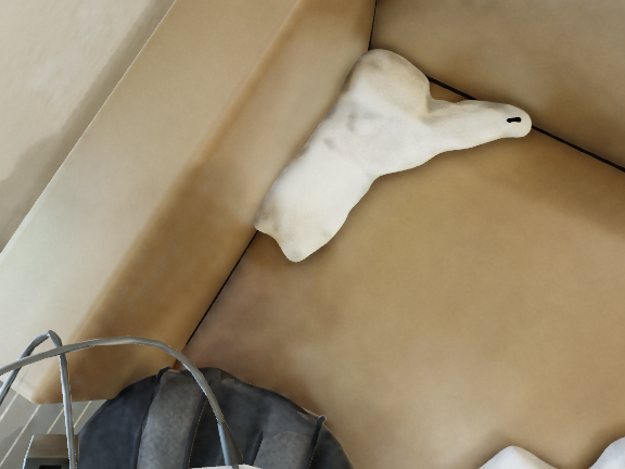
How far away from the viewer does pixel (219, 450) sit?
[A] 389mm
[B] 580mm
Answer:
[B]
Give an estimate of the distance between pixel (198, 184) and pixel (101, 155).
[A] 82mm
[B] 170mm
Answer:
[A]
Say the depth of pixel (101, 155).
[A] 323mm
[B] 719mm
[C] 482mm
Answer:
[C]
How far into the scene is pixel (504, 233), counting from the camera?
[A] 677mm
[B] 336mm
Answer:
[A]
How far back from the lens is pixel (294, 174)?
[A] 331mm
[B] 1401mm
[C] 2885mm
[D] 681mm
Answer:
[D]
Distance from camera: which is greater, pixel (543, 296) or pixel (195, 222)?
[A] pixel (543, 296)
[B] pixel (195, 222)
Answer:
[A]
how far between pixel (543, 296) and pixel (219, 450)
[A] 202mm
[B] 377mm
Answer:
[B]
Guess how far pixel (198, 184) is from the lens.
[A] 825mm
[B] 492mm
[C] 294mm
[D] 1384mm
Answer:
[B]
